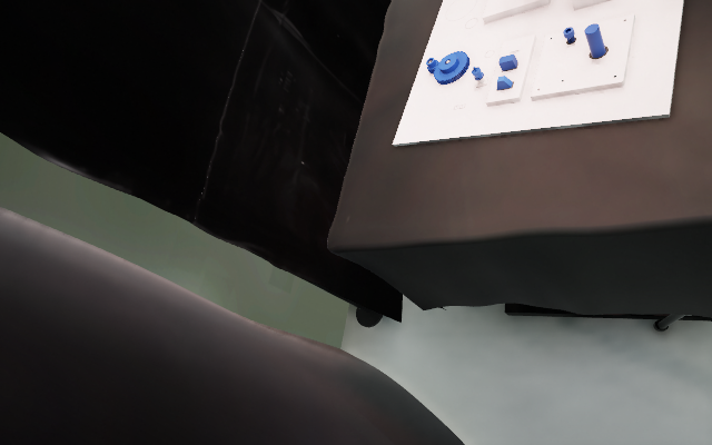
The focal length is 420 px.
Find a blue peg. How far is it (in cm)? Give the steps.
Position in the image: (596, 40)
Endpoints: (590, 24), (600, 56)
Apparent span = sqrt((600 - 590)^2 + (56 - 24)^2) = 34 px
Physical span ≈ 4.4 cm
Distance = focal length * physical span / apparent span = 420 * 4.4 / 34 = 54.4 cm
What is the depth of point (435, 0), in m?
0.846
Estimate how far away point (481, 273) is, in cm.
66.6
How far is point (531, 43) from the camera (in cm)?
61.6
